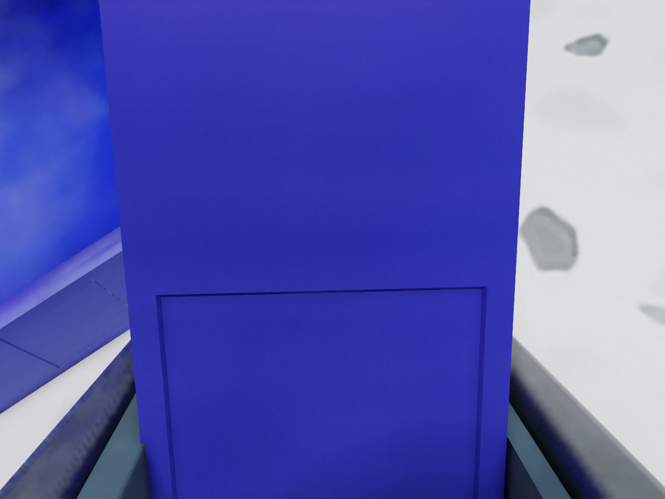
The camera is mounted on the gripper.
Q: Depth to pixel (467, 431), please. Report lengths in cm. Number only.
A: 5.4
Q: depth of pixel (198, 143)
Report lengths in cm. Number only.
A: 4.7
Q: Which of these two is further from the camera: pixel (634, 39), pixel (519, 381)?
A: pixel (634, 39)
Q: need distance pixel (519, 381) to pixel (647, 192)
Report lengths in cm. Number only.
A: 12.7
